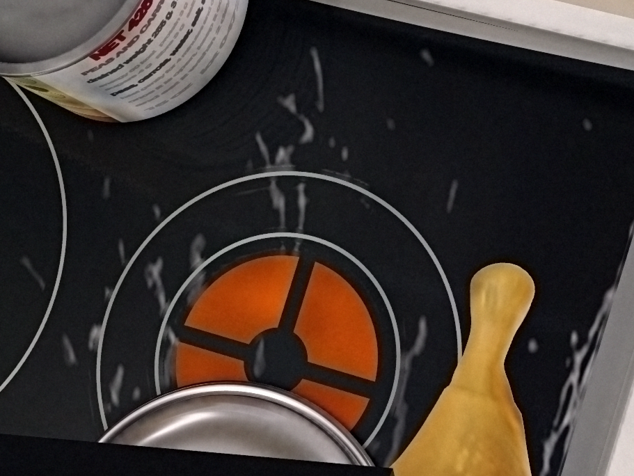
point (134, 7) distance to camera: 665 mm.
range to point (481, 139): 688 mm.
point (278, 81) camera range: 710 mm.
